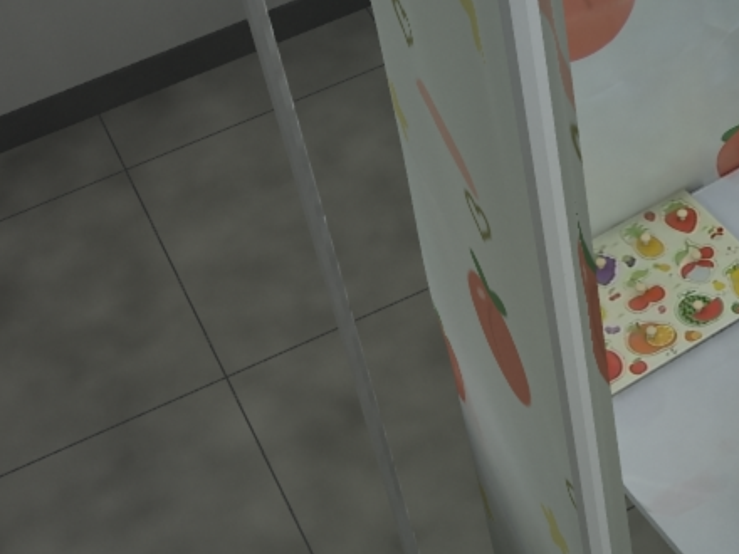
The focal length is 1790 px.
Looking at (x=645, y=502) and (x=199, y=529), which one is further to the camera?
(x=199, y=529)

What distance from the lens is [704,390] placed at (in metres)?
2.094

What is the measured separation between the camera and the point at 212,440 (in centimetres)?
311.8

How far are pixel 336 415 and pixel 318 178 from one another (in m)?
0.579

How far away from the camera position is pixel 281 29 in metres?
3.755

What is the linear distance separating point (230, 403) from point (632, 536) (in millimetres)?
758

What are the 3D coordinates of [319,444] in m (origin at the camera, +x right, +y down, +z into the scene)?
(-0.083, 0.284, 3.072)

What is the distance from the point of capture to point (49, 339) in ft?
10.945

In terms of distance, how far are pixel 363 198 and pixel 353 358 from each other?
1020 mm

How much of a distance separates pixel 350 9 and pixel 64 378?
1.040 metres

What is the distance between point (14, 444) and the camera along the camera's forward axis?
125.58 inches

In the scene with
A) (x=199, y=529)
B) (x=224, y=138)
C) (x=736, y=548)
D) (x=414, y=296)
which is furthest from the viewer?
(x=224, y=138)

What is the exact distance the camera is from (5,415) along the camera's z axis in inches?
127.39

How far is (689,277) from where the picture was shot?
2.202m

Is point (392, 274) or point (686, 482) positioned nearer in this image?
point (686, 482)

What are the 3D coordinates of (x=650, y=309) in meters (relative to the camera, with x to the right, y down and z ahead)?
(0.344, 0.040, 2.180)

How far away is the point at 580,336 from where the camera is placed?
1.231 meters
